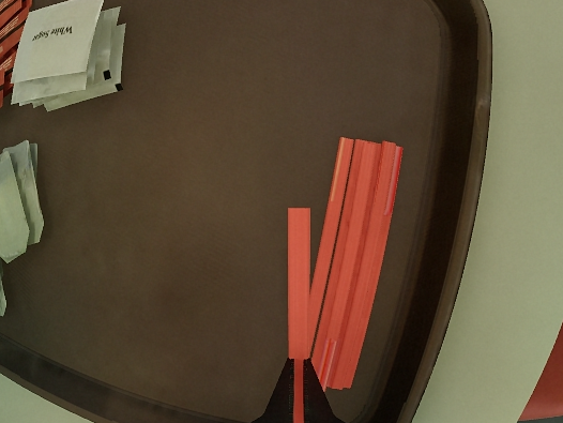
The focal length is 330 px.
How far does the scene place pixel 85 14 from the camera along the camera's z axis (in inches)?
4.72

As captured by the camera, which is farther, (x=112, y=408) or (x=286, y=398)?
(x=112, y=408)

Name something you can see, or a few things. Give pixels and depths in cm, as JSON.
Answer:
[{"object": "sugar sachet", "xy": [56, 32], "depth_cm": 11.9}, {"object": "red stirrer", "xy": [351, 250], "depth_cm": 15.0}]

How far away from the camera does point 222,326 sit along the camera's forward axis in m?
0.162

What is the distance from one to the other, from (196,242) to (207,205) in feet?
0.064

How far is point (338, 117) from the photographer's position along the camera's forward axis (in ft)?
0.496

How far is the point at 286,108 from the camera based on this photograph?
0.500ft

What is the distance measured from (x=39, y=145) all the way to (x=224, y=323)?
155 mm

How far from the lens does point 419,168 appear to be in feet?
0.494

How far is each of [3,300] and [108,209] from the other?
112mm

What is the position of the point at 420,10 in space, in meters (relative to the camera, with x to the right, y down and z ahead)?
(0.073, -0.110, 0.144)

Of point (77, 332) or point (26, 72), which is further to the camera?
point (77, 332)

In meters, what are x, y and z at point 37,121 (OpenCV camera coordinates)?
(-0.152, -0.056, 0.161)

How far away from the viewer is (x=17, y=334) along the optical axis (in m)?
0.173

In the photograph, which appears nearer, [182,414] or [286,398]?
[286,398]

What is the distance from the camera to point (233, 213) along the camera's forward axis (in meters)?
0.157

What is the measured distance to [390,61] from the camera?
148mm

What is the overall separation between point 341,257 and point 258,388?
0.087 m
